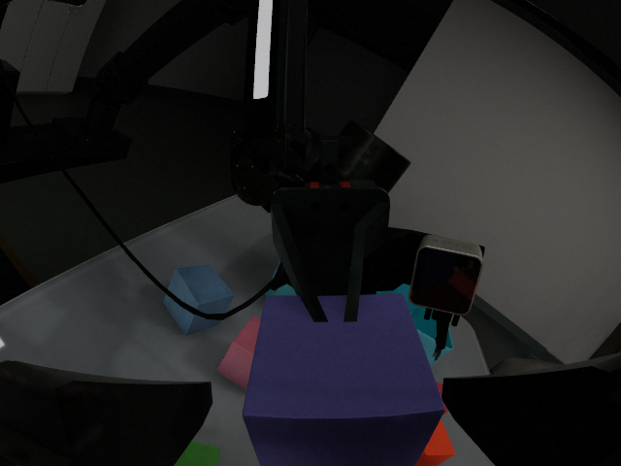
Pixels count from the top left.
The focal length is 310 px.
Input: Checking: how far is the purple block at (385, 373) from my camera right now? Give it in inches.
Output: Maybe 3.6 in.
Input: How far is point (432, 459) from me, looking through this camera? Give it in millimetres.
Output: Estimated at 298 mm.
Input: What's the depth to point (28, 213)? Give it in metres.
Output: Estimated at 1.183 m.
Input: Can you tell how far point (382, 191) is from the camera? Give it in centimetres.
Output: 15.5 cm, roughly.
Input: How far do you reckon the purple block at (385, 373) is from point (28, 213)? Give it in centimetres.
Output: Close to 186.4 cm.
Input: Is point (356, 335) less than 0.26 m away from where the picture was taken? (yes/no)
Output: Yes
